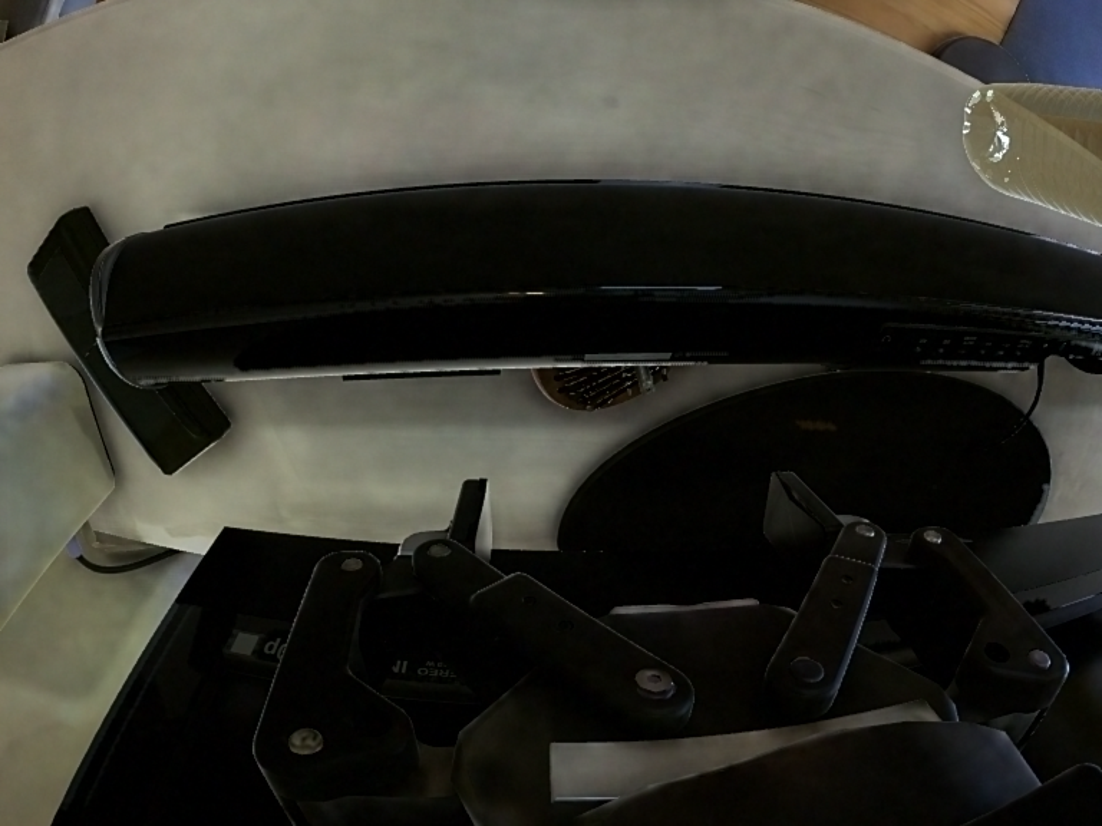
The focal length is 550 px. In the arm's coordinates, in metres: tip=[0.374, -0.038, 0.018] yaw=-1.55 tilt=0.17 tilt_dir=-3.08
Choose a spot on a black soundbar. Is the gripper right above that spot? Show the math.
Black soundbar: pixel (386, 293)
Spot straight below the gripper: (599, 383)
Offset right in the picture ~ -0.075 m
Offset up in the picture ~ 0.059 m
Picture right, in the arm's axes = (cos(yaw), sin(yaw)) = (cos(-1.55), sin(-1.55)) = (0.021, -1.000)
Picture up, in the arm's axes = (-sin(yaw), cos(yaw)) = (1.000, 0.021)
Move = offset right * picture right + offset up * picture up = -0.075 * (0.021, -1.000) + 0.059 * (1.000, 0.021) = (0.057, 0.076) m
Goal = tip + move = (0.374, -0.038) + (0.057, 0.076) = (0.431, 0.038) m
Distance to move = sqrt(0.057**2 + 0.076**2) = 0.095 m
Lined up (within 0.02 m)? 0.095 >= 0.02, so no
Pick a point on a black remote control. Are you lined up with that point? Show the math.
Black remote control: pixel (194, 419)
Spot straight below the gripper: (599, 383)
Offset right in the picture ~ -0.210 m
Offset up in the picture ~ -0.017 m
Picture right, in the arm's axes = (cos(yaw), sin(yaw)) = (cos(-1.55), sin(-1.55)) = (0.021, -1.000)
Picture up, in the arm's axes = (-sin(yaw), cos(yaw)) = (1.000, 0.021)
Move = offset right * picture right + offset up * picture up = -0.210 * (0.021, -1.000) + (-0.017) * (1.000, 0.021) = (-0.021, 0.210) m
Goal = tip + move = (0.374, -0.038) + (-0.021, 0.210) = (0.353, 0.172) m
Distance to move = sqrt((-0.021)**2 + 0.210**2) = 0.211 m
Lined up (within 0.02 m)? 0.211 >= 0.02, so no
